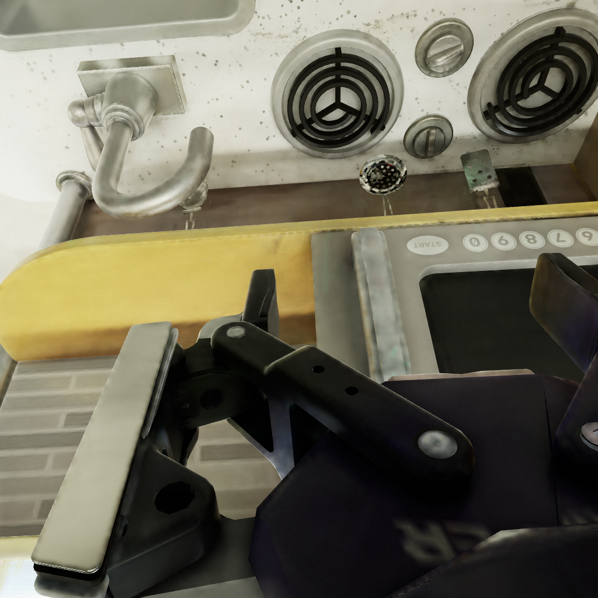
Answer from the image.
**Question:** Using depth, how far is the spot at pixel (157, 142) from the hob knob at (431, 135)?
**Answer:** about 29.7 centimeters

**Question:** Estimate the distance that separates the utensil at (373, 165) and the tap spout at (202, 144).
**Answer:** about 19.1 centimeters

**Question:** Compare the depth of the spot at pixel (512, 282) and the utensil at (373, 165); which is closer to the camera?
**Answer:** the spot at pixel (512, 282)

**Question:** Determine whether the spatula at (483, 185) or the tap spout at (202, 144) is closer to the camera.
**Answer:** the tap spout

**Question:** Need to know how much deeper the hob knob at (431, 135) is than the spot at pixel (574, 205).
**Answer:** about 21.0 centimeters

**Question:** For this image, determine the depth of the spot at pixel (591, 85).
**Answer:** about 46.4 centimeters

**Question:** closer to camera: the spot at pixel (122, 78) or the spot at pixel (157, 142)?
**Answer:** the spot at pixel (122, 78)

